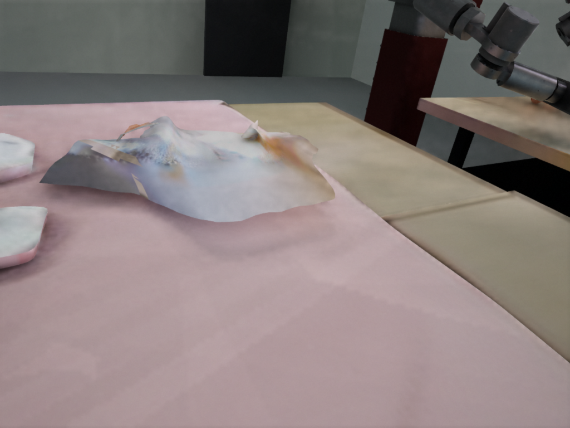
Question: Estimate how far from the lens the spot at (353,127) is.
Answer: 67.4 centimeters.

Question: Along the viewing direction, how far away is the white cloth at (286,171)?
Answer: 41.5 centimeters.

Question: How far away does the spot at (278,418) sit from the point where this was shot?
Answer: 20.1 centimeters.

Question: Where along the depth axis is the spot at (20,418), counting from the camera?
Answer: 18.5 centimeters.

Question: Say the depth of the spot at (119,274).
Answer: 27.9 centimeters.

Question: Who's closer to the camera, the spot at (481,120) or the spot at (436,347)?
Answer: The spot at (436,347).

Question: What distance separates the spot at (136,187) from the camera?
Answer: 36.6 centimeters.

